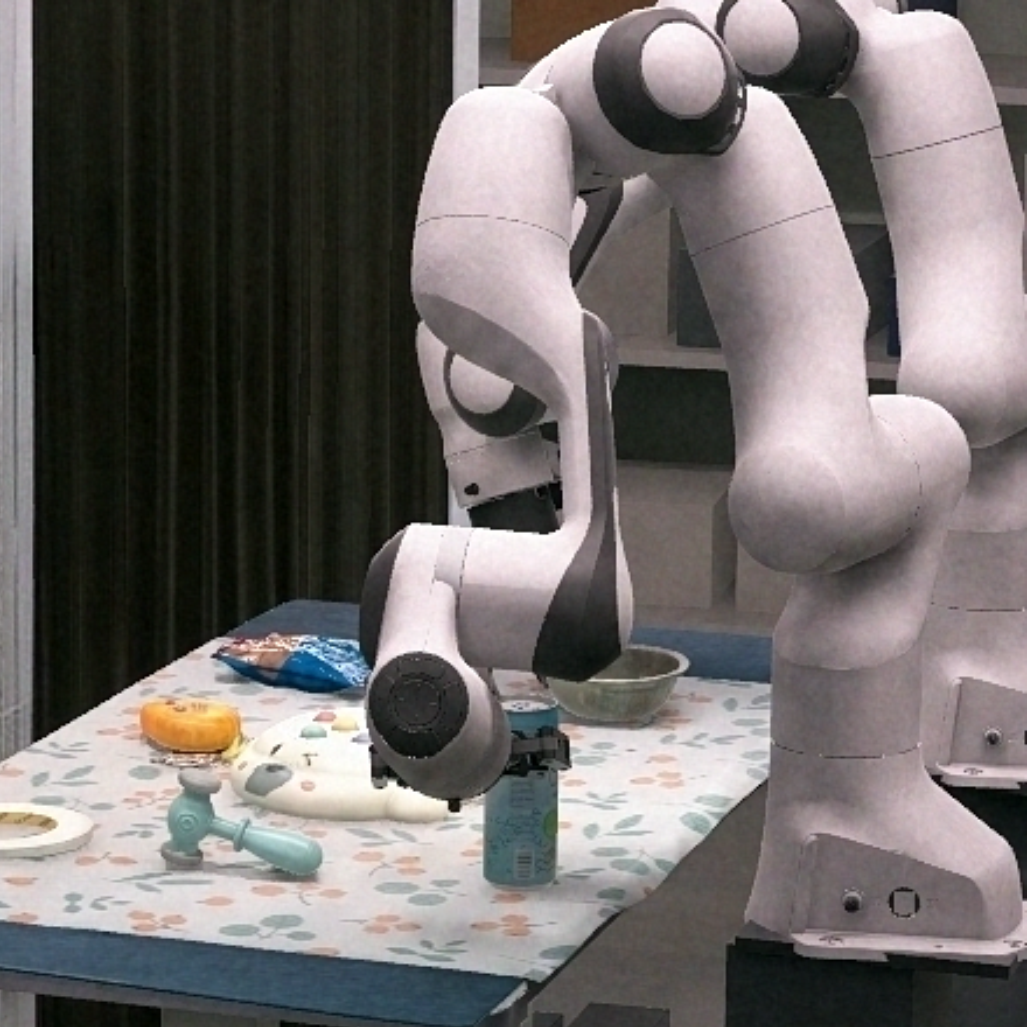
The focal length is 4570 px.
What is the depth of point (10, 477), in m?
4.468
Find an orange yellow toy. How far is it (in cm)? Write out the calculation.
Location: (211, 720)
Edge pixels: (147, 734), (242, 734)
Span in the image = 242 - 147 = 95 px
True span ≈ 8.1 cm
Depth = focal length × true span / span in the image = 4570 × 8.1 / 95 = 389.7 cm
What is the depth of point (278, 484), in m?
4.597
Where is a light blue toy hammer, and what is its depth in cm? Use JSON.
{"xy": [264, 843], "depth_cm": 351.8}
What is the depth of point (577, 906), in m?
3.440
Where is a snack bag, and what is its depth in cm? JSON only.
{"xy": [311, 654], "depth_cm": 409.4}
